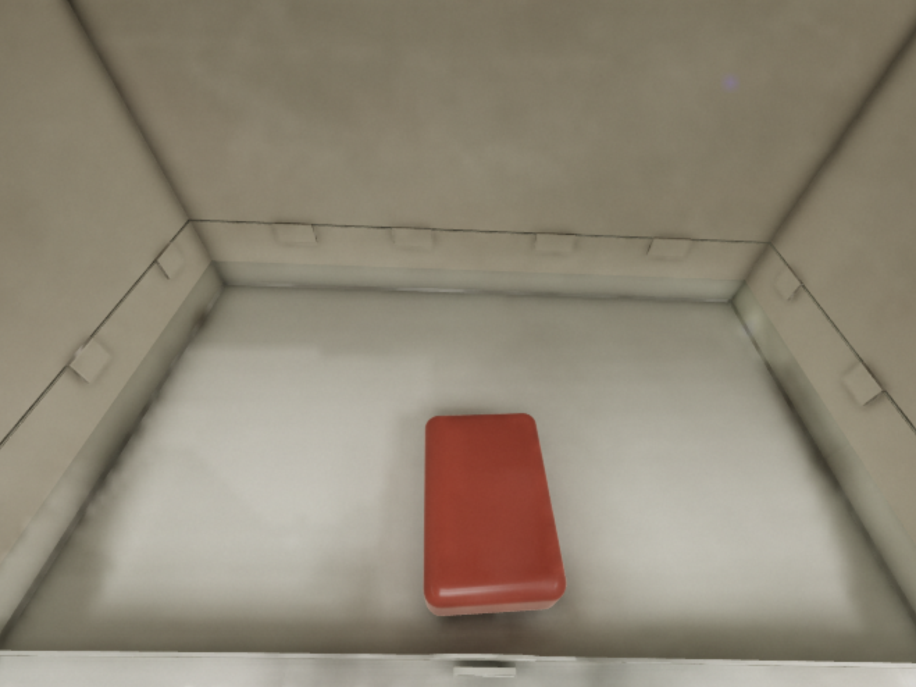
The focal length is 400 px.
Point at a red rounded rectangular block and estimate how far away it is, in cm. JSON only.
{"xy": [480, 547], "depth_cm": 18.3}
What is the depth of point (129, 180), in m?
0.249
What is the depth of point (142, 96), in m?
0.240
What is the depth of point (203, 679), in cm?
14.9
